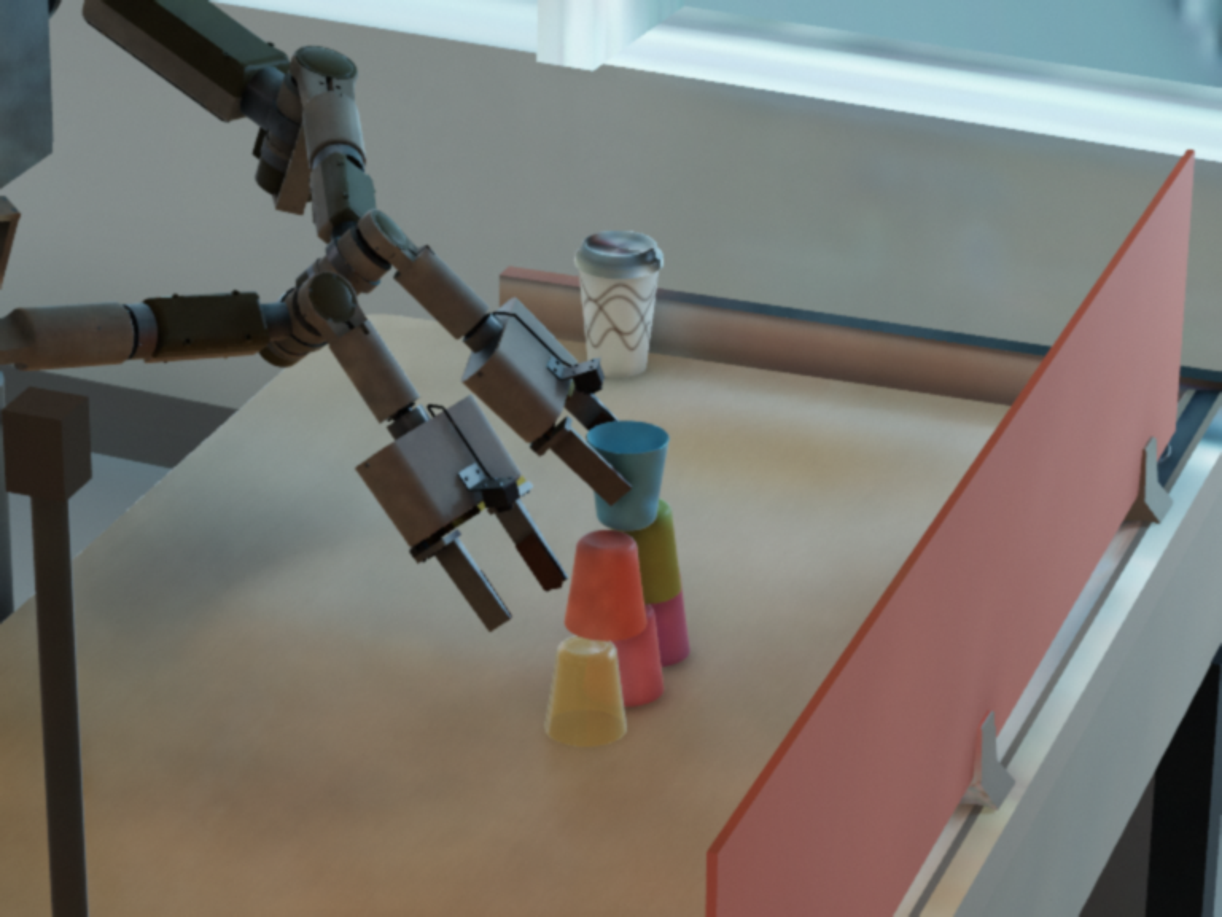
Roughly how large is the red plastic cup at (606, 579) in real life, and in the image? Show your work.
True size: about 10.1 cm
Endpoints: (606, 530), (606, 641)
Size in pixels = 641 - 530 = 111 px
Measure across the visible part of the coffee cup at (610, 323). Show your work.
True size: about 7.2 cm
Endpoints: (584, 323), (651, 323)
Size in pixels = 651 - 584 = 67 px
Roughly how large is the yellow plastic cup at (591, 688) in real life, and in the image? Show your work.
True size: about 9.7 cm
Endpoints: (582, 746), (599, 640)
Size in pixels = sqrt((599 - 582)^2 + (746 - 640)^2) = 107 px
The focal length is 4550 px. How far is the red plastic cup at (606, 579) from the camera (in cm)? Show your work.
Distance = focal length * true size / size in pixels = 4550 * 10.1 / 111 = 414.0 cm
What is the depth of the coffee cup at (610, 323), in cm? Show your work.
Distance = focal length * true size / size in pixels = 4550 * 7.2 / 67 = 489.0 cm
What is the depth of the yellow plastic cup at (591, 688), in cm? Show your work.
Distance = focal length * true size / size in pixels = 4550 * 9.7 / 107 = 412.5 cm
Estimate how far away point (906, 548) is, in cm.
448.7
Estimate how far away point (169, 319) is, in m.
3.809
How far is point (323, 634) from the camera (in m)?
4.294
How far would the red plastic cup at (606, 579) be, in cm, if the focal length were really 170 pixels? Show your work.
Distance = focal length * true size / size in pixels = 170 * 10.1 / 111 = 15.5 cm
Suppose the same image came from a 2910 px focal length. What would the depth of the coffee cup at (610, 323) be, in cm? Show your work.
Distance = focal length * true size / size in pixels = 2910 * 7.2 / 67 = 312.7 cm
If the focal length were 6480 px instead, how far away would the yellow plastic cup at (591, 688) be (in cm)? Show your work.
Distance = focal length * true size / size in pixels = 6480 * 9.7 / 107 = 587.4 cm
